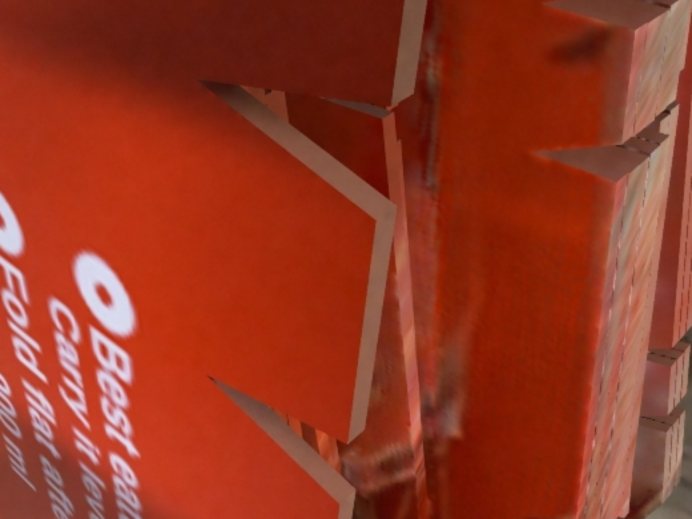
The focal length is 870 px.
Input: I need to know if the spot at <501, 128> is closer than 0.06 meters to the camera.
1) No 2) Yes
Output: 1
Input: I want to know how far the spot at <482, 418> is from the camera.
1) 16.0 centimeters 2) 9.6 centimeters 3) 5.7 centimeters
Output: 1
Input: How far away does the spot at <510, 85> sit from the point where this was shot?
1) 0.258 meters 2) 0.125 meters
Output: 2
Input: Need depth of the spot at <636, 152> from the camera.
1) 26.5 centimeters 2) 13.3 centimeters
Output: 2
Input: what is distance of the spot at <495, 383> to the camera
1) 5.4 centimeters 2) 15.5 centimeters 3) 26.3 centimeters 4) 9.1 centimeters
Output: 2
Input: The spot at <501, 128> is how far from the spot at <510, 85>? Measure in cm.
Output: 0.7 centimeters
